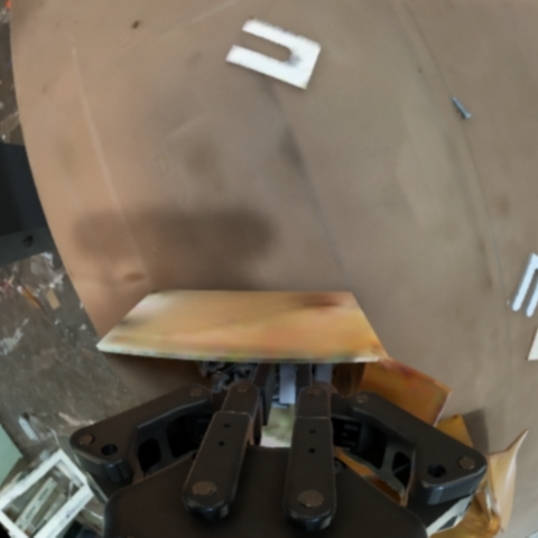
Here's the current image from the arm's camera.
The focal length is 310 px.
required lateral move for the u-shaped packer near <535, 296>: right
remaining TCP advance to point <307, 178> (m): 0.04
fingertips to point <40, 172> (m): 0.21
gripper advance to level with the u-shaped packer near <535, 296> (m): 0.07
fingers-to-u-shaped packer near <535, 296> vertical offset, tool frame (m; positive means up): 0.02
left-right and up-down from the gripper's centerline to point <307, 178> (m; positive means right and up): 0.01, 0.10
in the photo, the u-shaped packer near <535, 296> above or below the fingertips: above
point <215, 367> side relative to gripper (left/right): left
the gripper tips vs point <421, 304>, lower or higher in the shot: lower
